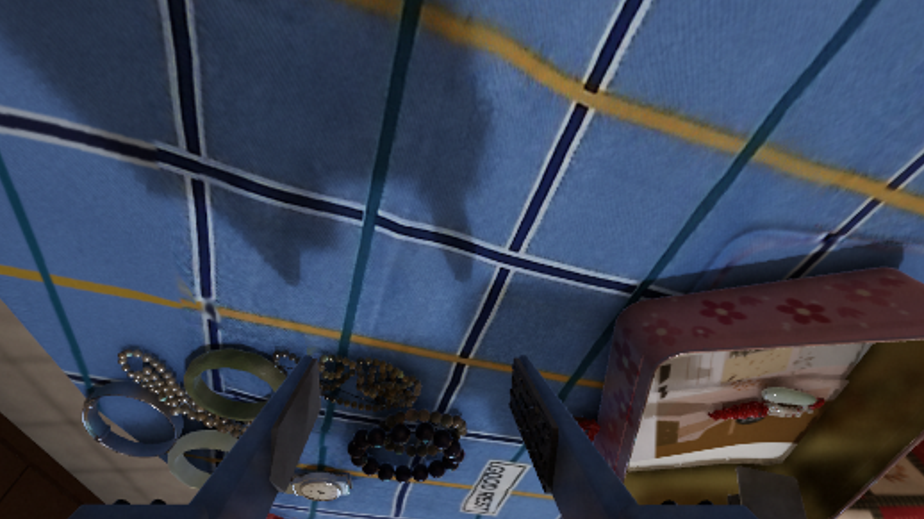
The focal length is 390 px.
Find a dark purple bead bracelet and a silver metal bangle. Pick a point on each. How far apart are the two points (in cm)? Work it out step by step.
Dark purple bead bracelet: at (402, 471), depth ≈ 31.9 cm
Silver metal bangle: at (132, 450), depth ≈ 29.9 cm
Difference across the image ≈ 20.8 cm
Depth difference = 31.9 - 29.9 = 2.0 cm
Distance = √(difference across the image² + depth difference²) = √(20.8² + 2.0²) = 20.9 cm
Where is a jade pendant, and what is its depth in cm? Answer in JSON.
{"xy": [753, 411], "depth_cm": 26.6}
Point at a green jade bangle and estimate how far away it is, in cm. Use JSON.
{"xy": [193, 371], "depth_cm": 23.8}
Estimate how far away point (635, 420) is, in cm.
22.9
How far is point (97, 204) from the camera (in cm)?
18.4
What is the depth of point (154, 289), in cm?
21.5
